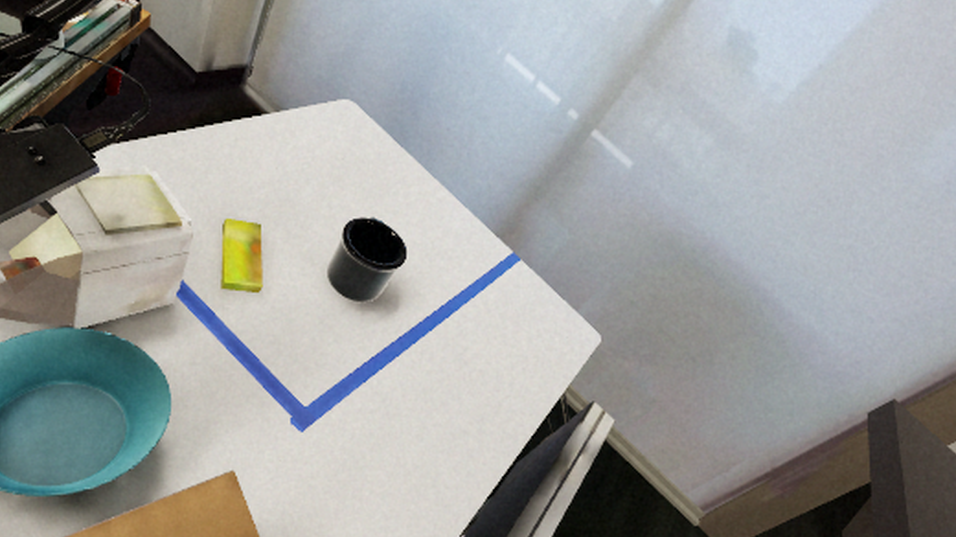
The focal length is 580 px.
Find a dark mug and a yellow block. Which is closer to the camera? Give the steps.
Dark mug: pixel (374, 241), depth ≈ 94.6 cm
Yellow block: pixel (247, 262), depth ≈ 84.6 cm
Comparison: 84.6 < 94.6
Closer: yellow block
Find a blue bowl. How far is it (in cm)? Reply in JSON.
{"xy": [41, 403], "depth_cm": 60.9}
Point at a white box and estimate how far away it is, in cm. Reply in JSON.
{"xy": [78, 289], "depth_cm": 62.8}
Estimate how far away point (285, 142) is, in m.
1.081
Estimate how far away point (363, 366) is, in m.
0.852
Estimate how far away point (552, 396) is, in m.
1.019
